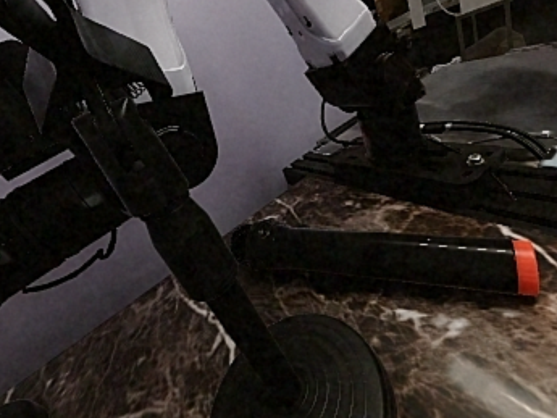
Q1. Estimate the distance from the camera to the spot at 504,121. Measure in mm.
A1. 340 mm

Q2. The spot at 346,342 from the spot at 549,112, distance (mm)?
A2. 366 mm

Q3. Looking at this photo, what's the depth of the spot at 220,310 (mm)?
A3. 135 mm

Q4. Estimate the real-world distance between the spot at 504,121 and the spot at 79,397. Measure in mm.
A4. 531 mm

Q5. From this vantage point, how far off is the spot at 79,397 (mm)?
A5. 275 mm

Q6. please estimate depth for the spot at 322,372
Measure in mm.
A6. 181 mm

